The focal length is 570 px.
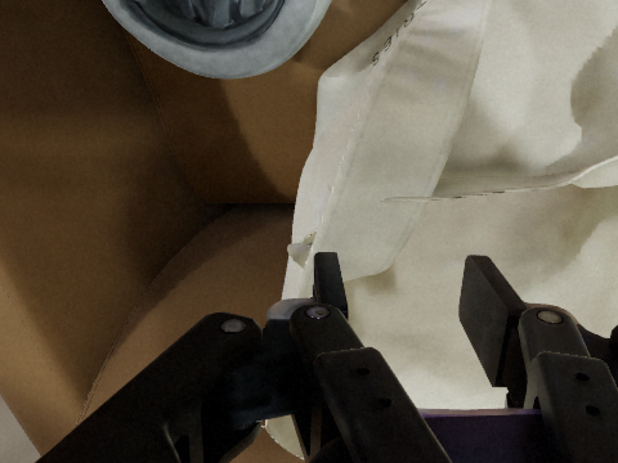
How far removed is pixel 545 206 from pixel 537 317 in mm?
389

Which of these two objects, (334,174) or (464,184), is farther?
(334,174)

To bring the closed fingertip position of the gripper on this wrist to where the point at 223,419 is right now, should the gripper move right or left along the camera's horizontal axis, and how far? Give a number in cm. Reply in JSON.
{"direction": "left", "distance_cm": 4.5}

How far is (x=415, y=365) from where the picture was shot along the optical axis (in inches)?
14.40

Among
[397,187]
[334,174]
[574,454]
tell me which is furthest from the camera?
[334,174]

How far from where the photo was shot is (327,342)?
0.112 metres

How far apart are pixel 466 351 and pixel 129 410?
1.061 ft

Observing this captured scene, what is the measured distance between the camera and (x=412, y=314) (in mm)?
414

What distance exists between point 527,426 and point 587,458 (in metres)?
0.017

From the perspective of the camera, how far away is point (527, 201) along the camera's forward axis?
0.500m

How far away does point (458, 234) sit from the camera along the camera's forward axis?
1.574 ft

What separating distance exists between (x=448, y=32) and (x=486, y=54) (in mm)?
62

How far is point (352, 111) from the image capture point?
289 millimetres

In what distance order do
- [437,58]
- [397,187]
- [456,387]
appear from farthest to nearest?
[456,387]
[437,58]
[397,187]

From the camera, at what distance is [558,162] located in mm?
235

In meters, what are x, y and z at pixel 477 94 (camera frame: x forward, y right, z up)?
(0.265, 0.079, 0.064)

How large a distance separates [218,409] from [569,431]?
6.8 cm

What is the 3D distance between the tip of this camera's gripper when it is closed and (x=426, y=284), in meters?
0.273

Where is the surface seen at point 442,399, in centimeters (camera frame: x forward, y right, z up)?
(34.8, 8.2, -10.3)

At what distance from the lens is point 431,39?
230 millimetres

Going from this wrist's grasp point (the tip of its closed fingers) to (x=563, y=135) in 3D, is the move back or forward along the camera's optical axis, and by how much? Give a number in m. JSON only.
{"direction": "forward", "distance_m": 0.072}

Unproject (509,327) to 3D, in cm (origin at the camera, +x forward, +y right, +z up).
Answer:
(13.5, 4.8, -2.3)

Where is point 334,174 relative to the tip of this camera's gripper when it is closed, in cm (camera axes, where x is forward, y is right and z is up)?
(6.8, -1.7, 4.0)

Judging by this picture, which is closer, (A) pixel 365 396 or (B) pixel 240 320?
(A) pixel 365 396

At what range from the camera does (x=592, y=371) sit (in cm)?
9.8

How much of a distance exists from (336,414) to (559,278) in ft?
1.172

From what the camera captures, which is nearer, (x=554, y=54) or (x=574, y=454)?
(x=574, y=454)
